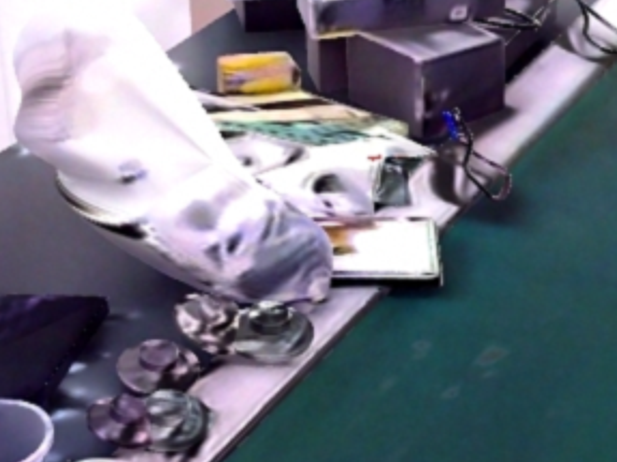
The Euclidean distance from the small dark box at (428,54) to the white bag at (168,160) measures 273 millimetres.
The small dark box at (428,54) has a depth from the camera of 1130 millimetres.
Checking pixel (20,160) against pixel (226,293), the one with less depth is pixel (226,293).
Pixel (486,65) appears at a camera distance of 1162 millimetres.
